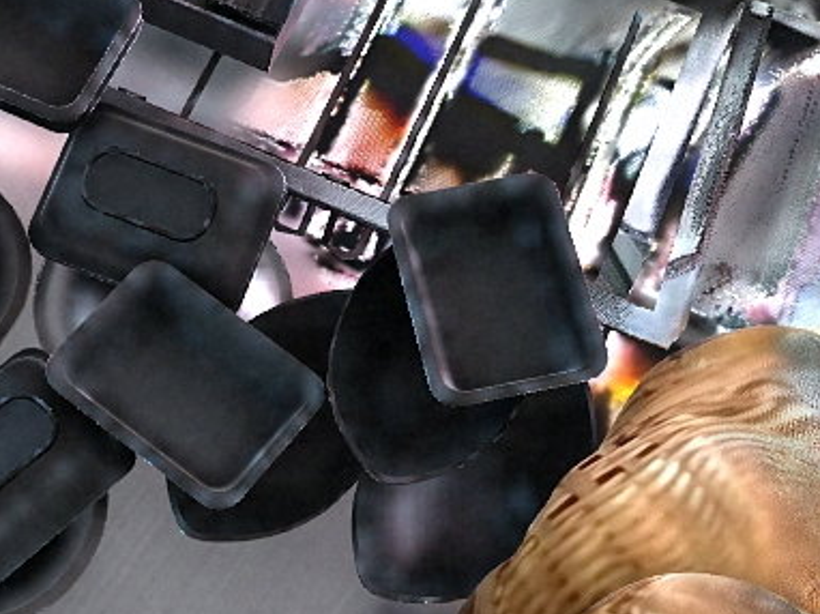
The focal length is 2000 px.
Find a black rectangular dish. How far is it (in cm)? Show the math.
Position in the image: (518, 297)
Opposite edges: (410, 310), (581, 266)
Size in the image = √((581 − 410)² + (310 − 266)²) = 177 px
True size ≈ 6.8 cm
Distance from the camera = focal length × true size ÷ size in the image = 2000 × 6.8 ÷ 177 = 76.8 cm
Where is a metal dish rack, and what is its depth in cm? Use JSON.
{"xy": [623, 318], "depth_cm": 80.9}
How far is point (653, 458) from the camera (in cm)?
74.4
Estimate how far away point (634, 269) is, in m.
0.81
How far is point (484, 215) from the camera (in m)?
0.80
